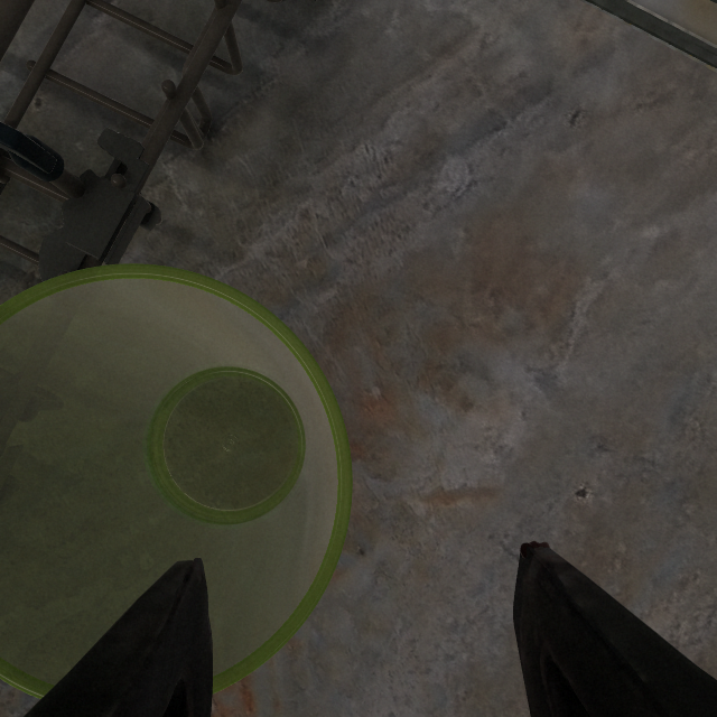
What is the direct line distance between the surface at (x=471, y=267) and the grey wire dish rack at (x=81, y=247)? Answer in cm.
Close to 14.8 cm.
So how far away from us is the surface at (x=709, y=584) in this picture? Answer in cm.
Close to 27.3 cm.
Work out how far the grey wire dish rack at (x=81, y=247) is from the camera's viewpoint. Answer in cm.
The depth is 18.8 cm.
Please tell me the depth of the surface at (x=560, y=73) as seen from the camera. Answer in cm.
Depth: 28.4 cm.
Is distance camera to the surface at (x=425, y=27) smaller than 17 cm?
No.
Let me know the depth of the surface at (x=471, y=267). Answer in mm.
About 277 mm.
